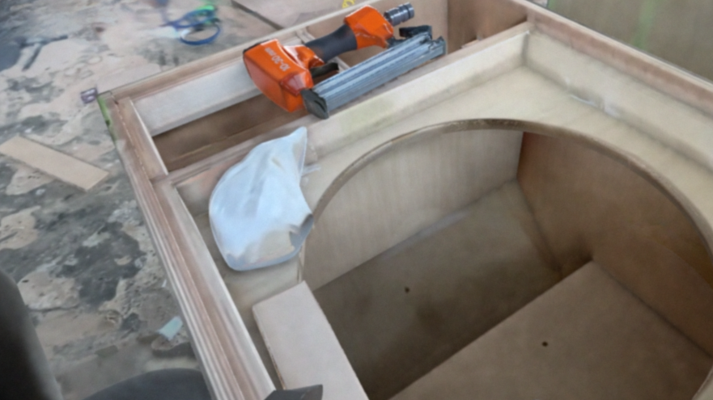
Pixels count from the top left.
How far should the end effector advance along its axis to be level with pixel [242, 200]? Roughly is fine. 26 cm
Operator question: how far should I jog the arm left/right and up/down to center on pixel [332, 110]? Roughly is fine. 11 cm left, then 23 cm up
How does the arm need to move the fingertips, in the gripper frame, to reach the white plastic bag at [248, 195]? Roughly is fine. 18 cm left, then 11 cm up, then 26 cm forward
